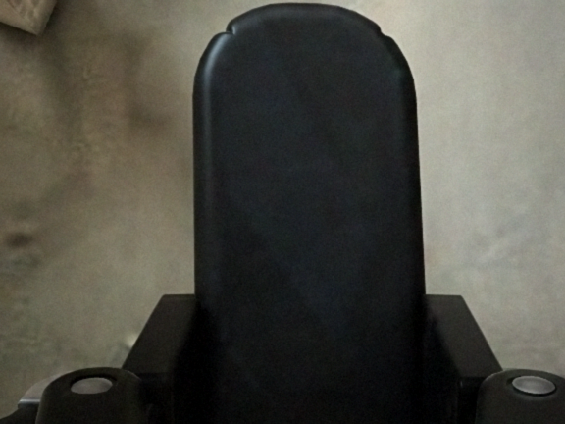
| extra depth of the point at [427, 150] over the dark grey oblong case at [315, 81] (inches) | 6 |
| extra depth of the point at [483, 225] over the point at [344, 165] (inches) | 5 |
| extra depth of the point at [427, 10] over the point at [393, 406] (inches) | 6 |
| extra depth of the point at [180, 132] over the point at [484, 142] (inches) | 3 |
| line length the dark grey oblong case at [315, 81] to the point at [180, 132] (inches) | 9 |
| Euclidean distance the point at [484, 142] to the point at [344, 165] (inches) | 6 |
